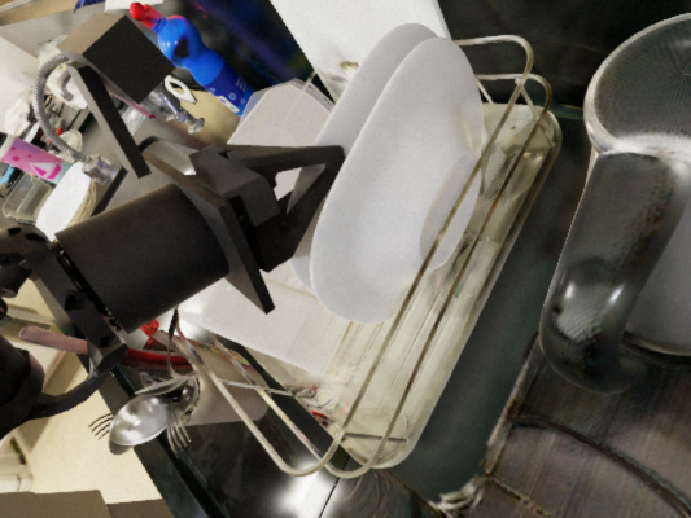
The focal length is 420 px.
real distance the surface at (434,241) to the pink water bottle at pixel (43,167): 1311 mm
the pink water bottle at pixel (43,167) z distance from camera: 1271 mm
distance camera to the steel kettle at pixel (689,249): 181 mm
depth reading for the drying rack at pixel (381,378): 438 mm
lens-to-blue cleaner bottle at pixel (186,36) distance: 667 mm
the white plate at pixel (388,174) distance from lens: 280 mm
